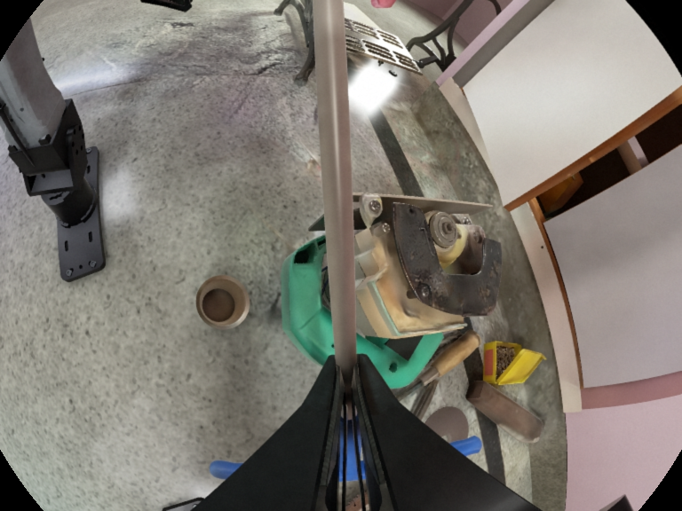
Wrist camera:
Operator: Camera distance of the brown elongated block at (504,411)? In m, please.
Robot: 0.376
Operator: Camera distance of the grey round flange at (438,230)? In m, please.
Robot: 0.209
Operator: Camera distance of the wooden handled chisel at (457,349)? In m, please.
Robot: 0.364
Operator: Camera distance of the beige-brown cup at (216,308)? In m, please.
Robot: 0.293
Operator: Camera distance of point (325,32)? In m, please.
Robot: 0.043
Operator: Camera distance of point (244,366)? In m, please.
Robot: 0.287
